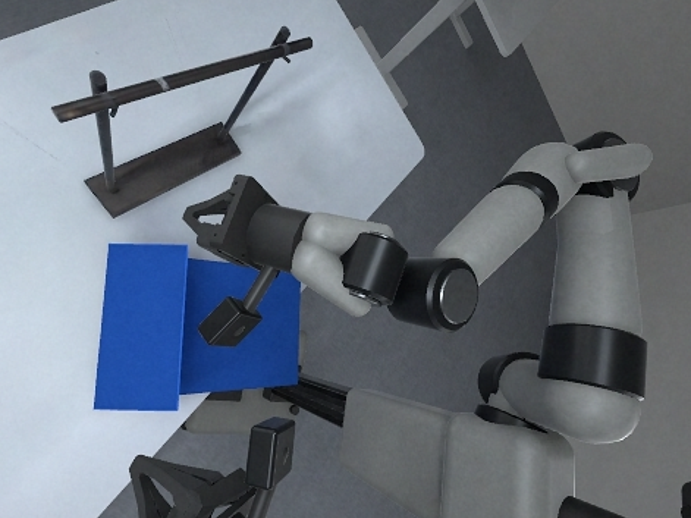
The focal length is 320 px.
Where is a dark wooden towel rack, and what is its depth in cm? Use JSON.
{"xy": [201, 151], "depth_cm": 75.3}
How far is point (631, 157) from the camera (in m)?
0.331
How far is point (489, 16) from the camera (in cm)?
151.7
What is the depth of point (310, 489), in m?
1.673
